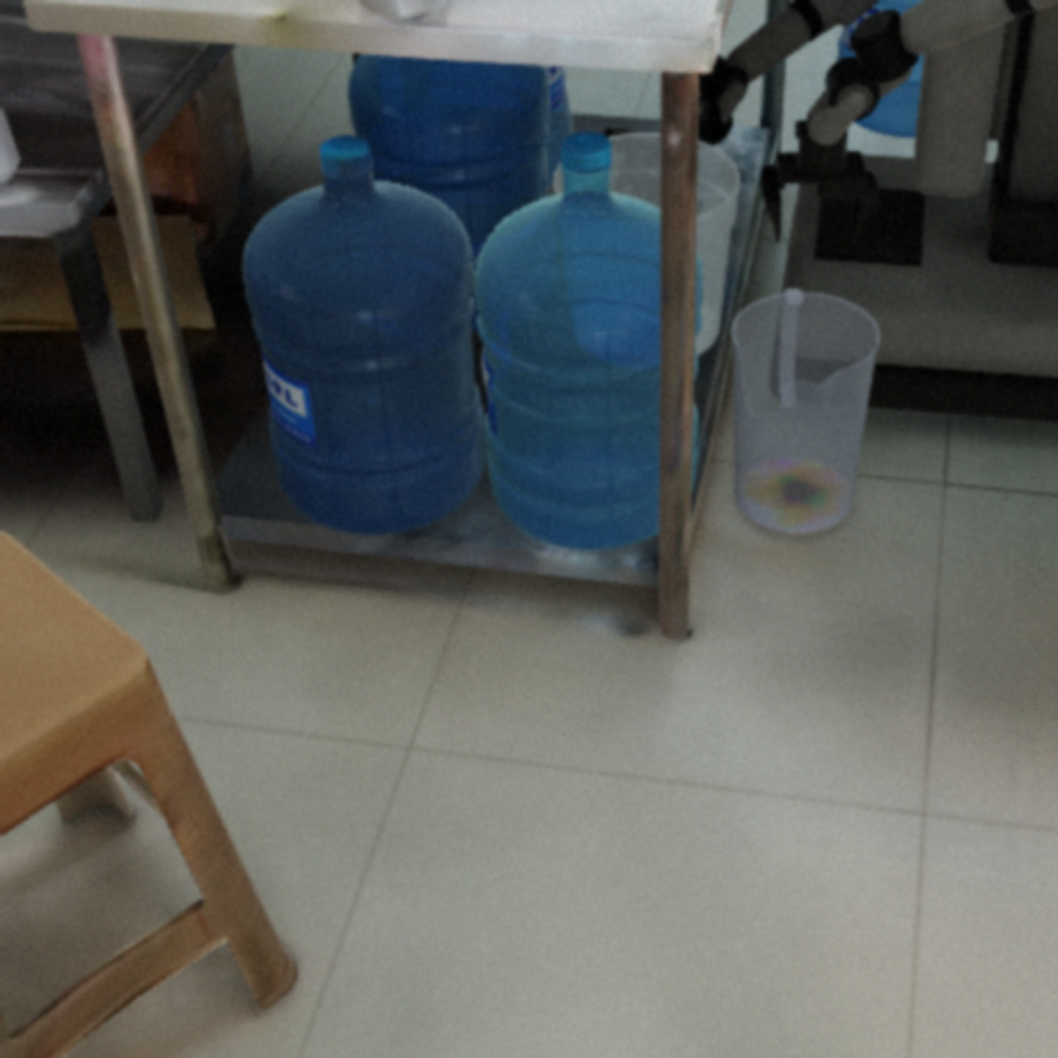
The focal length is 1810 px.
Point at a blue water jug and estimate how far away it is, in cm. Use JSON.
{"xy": [413, 438], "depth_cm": 216.9}
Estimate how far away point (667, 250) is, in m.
1.88
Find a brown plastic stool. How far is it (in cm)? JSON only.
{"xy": [104, 711], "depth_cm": 155.4}
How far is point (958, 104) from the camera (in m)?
2.37
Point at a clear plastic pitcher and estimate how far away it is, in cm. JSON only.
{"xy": [779, 337], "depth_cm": 238.2}
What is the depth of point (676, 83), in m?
1.75
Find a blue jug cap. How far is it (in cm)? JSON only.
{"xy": [587, 154], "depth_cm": 197.0}
